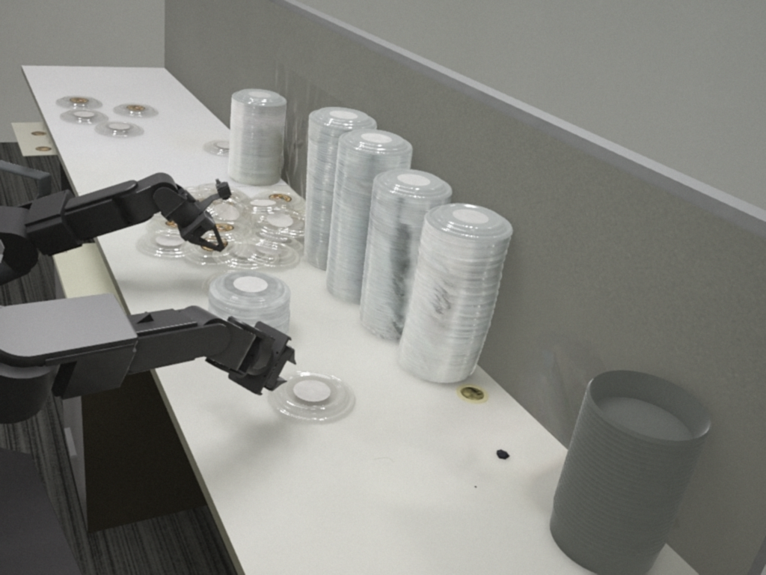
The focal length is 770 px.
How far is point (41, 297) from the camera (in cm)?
296.6
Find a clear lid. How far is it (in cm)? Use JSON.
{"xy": [303, 403], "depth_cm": 130.7}
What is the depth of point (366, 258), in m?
1.544
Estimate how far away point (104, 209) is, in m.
1.501
